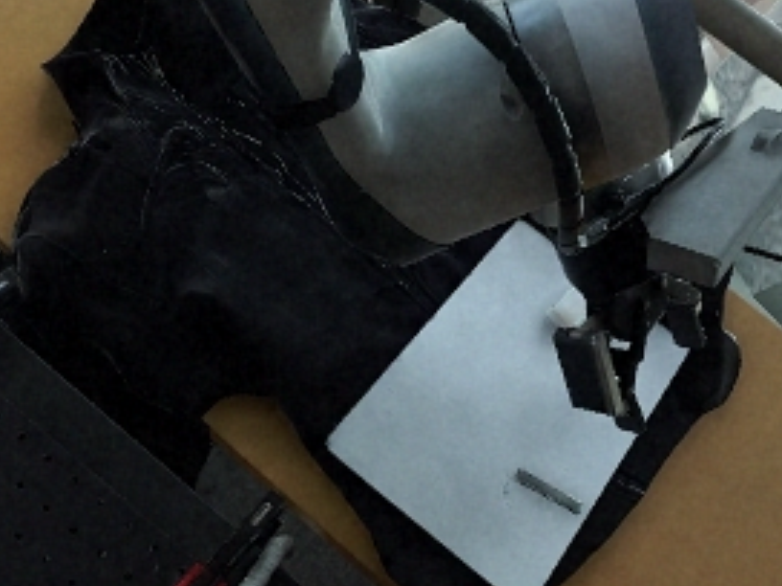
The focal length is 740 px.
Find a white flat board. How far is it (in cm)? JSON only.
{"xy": [501, 357], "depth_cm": 63.8}
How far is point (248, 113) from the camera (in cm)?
67.4
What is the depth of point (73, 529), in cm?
52.8
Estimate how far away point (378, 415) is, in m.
0.592
